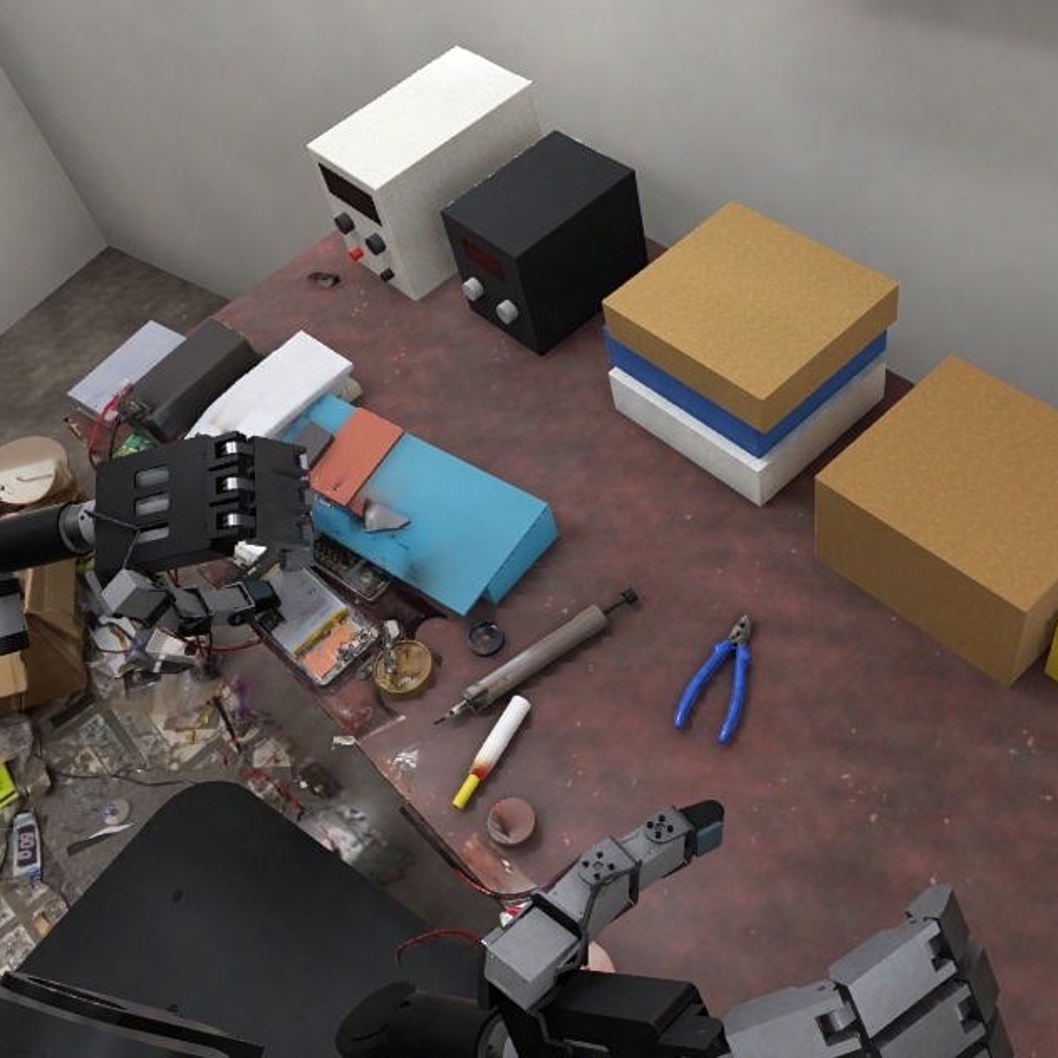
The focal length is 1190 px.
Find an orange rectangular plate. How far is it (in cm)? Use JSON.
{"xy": [357, 451], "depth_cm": 114.6}
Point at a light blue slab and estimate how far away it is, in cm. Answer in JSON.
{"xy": [471, 539], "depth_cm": 105.7}
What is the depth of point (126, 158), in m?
2.398
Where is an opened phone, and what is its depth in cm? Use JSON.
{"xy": [309, 637], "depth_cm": 106.2}
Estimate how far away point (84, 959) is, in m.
1.300
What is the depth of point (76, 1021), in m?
0.290
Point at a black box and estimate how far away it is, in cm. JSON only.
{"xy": [565, 225], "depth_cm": 114.5}
